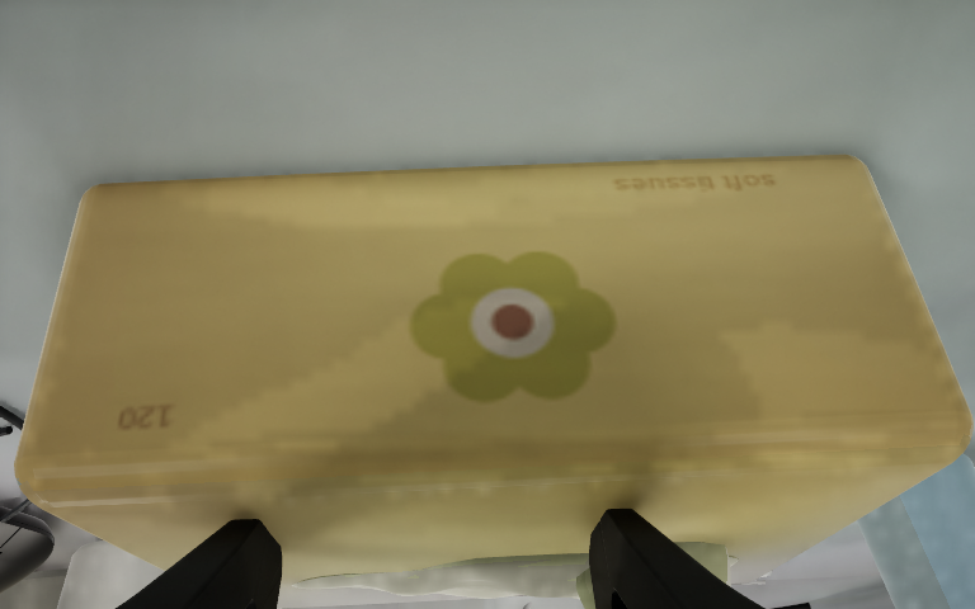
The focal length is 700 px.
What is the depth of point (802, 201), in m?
0.11
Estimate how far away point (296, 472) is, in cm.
8.9
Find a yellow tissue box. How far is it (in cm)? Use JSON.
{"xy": [474, 412], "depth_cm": 9.1}
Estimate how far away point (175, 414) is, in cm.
9.1
